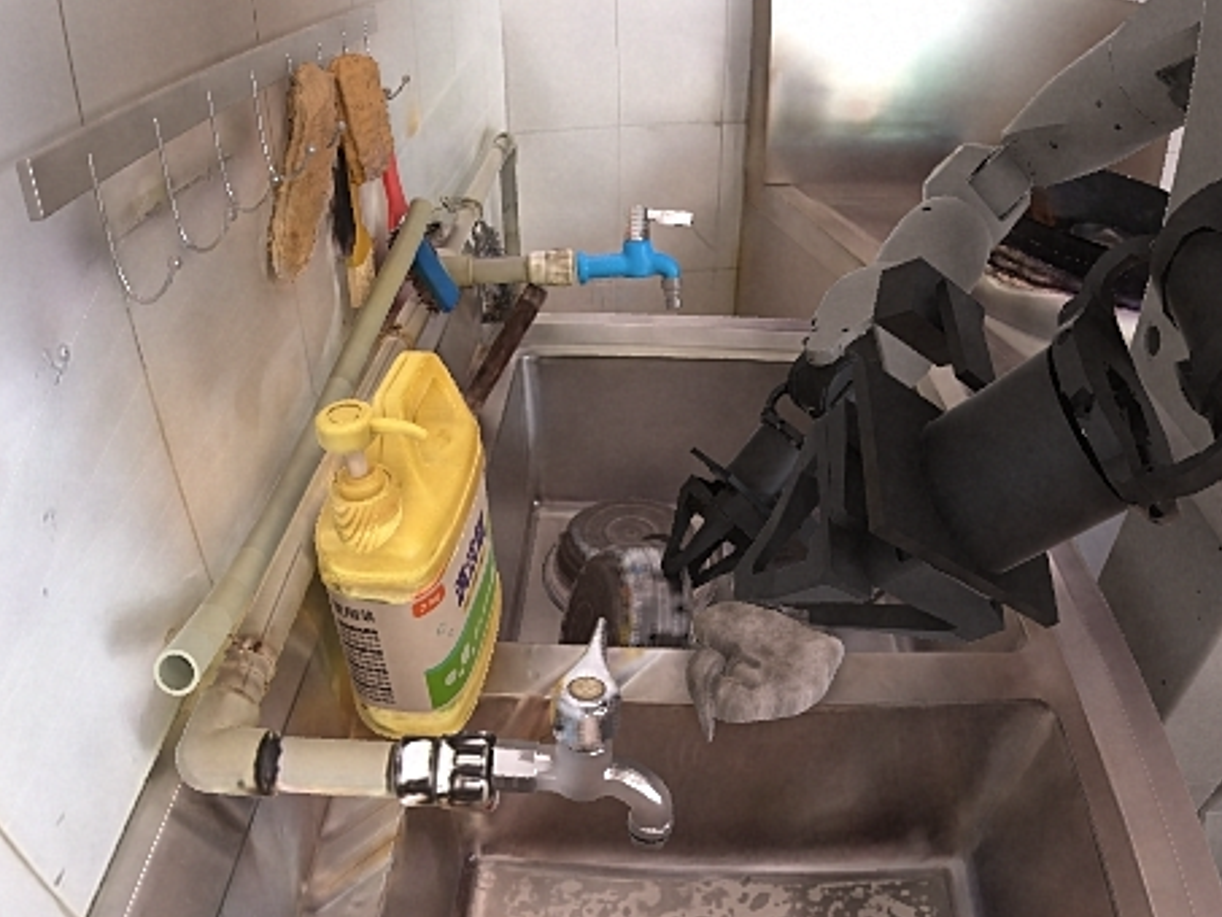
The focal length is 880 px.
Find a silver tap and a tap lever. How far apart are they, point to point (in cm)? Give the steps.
Silver tap: at (551, 761), depth: about 35.3 cm
Tap lever: at (586, 702), depth: about 33.3 cm
Gap in the image plane: about 3.3 cm
Depth gap = 35.3 - 33.3 = 2.0 cm
Total distance = sqrt(gap in the image plane^2 + depth gap^2) = sqrt(3.3^2 + 2.0^2) = 3.9 cm
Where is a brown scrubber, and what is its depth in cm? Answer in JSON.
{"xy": [306, 211], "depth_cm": 50.9}
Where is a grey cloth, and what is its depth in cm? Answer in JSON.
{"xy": [759, 662], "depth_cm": 56.9}
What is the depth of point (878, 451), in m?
0.252
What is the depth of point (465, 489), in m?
0.503
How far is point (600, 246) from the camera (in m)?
1.612
